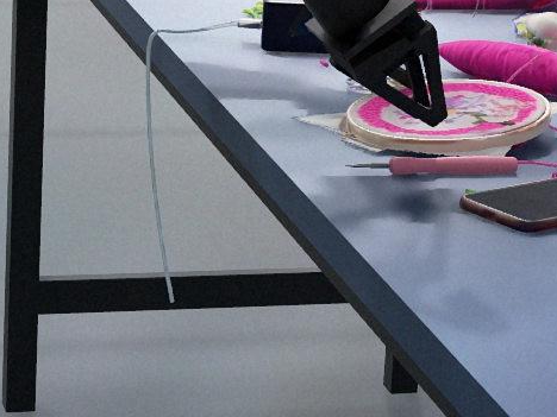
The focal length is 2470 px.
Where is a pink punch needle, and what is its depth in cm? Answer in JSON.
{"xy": [401, 168], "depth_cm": 183.8}
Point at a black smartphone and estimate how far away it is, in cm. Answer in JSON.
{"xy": [550, 200], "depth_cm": 177.4}
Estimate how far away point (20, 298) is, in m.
3.313
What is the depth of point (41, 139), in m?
3.264
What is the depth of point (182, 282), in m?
3.387
